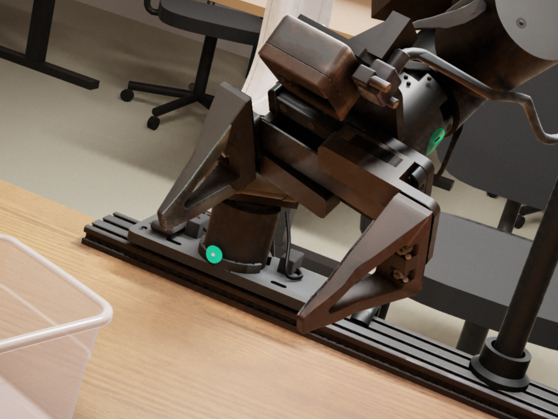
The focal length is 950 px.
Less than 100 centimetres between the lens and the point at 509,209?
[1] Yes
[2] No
[2]
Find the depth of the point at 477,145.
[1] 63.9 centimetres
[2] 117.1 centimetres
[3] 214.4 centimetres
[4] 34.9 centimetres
[3]
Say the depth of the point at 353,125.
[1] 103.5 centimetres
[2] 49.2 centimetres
[2]
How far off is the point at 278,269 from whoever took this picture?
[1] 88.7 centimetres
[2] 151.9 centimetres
[1]
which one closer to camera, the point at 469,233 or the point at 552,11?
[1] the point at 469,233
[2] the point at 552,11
[2]
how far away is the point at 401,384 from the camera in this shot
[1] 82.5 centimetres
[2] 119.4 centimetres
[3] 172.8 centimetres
[1]
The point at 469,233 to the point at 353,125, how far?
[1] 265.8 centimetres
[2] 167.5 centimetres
[2]
